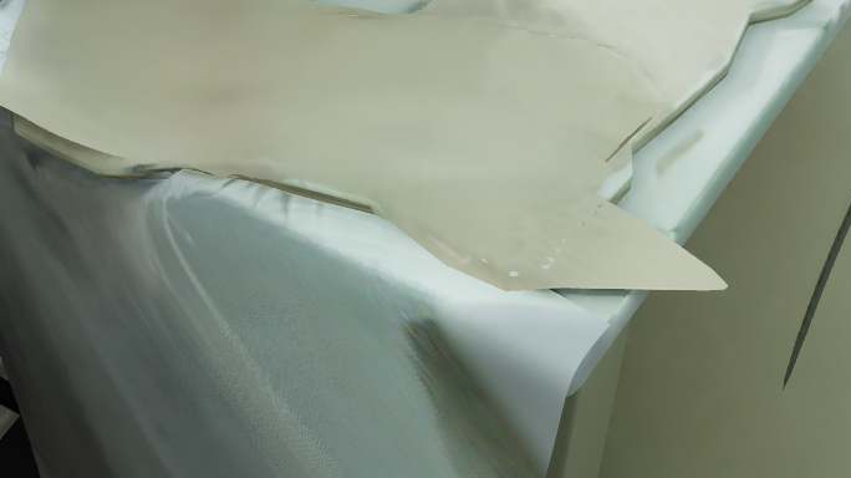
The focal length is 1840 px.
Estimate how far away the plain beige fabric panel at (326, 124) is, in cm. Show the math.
True span ≈ 34.2 cm
Edges: (3, 65), (607, 176)
Apparent span = sqrt((607 - 3)^2 + (176 - 65)^2) = 614 px
Depth = focal length * true span / apparent span = 1840 * 34.2 / 614 = 102.5 cm
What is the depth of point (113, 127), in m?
0.998
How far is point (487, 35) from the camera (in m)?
1.067
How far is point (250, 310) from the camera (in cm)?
98.5
